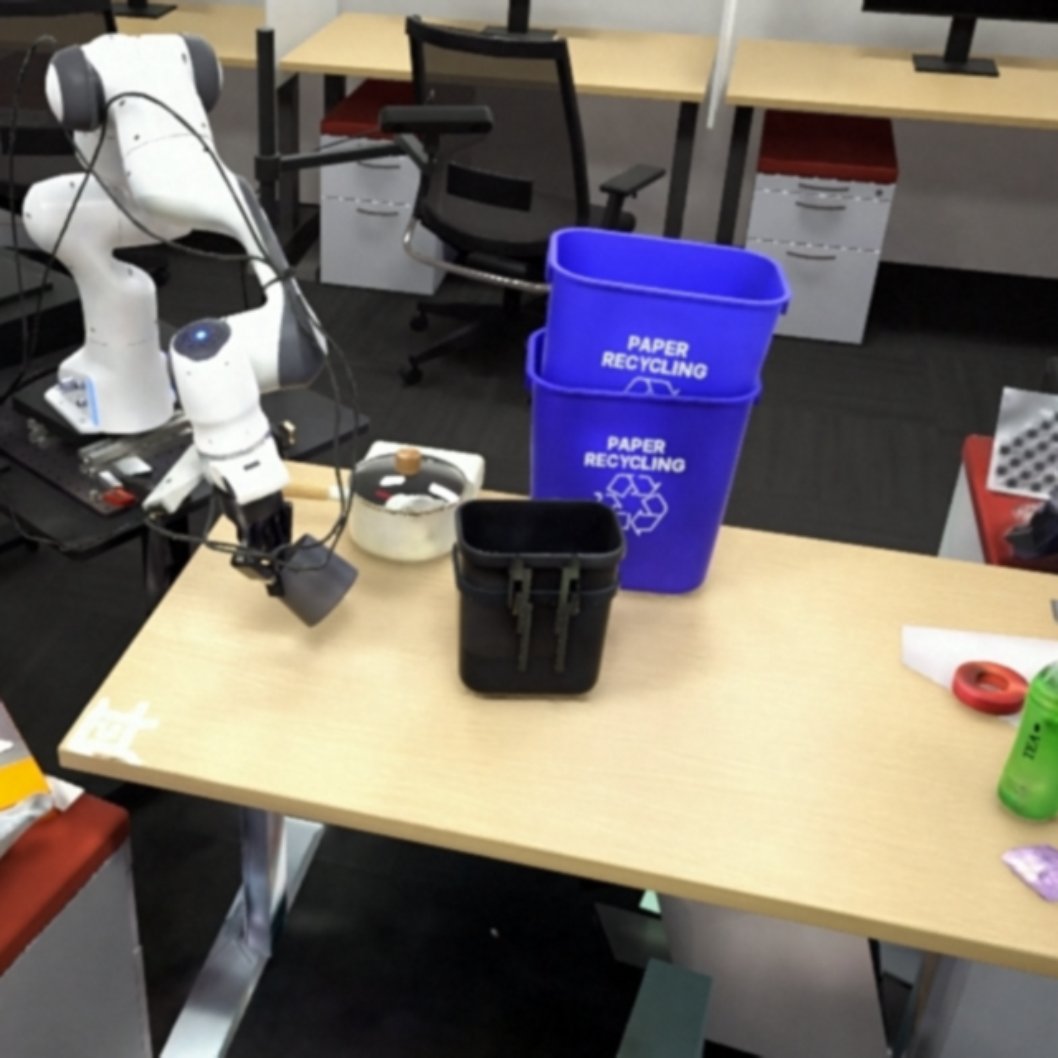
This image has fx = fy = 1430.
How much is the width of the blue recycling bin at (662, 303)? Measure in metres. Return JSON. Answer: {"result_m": 0.27}
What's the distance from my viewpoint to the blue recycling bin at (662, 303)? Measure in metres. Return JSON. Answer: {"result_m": 1.70}
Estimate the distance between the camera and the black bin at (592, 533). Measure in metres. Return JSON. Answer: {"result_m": 1.72}
